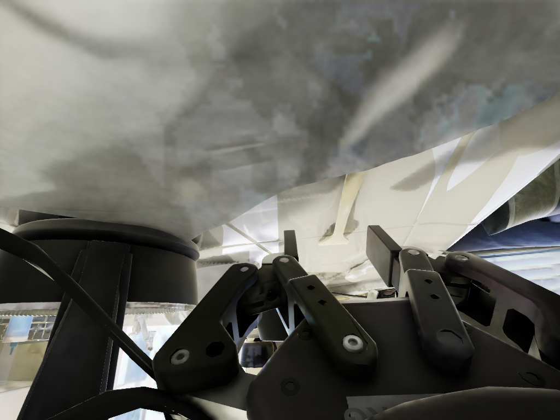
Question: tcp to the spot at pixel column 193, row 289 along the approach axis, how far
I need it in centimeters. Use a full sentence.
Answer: The along-axis distance from the fingertips to the spot at pixel column 193, row 289 works out to 4.0 centimeters.

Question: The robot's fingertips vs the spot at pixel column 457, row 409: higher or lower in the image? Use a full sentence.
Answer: In the image, the robot's fingertips appear higher than the spot at pixel column 457, row 409.

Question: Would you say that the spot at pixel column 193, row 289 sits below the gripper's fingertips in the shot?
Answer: Yes.

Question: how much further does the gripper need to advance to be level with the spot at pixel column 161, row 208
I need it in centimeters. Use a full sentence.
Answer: Ignoring sideways offset, the spot at pixel column 161, row 208 is ahead of the fingertips along the approach axis by 0.5 centimeters.

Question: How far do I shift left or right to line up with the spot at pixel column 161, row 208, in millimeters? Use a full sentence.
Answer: I need to move sideways to line up with the spot at pixel column 161, row 208, and the move is 110 millimeters left.

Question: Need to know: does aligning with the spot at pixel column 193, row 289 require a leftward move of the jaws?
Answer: Yes

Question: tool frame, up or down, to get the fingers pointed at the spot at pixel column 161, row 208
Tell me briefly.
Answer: Go up.

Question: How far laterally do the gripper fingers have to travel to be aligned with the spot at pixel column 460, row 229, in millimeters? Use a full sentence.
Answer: Lining my fingers up with the spot at pixel column 460, row 229 takes a sideways move of 129 millimeters right.

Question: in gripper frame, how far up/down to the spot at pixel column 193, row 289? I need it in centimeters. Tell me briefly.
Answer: You'd move 6.5 centimeters down.

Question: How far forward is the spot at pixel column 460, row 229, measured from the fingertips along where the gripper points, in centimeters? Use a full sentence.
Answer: Depth-wise, along the approach, the spot at pixel column 460, row 229 lies in front of the fingers by 6.0 centimeters.

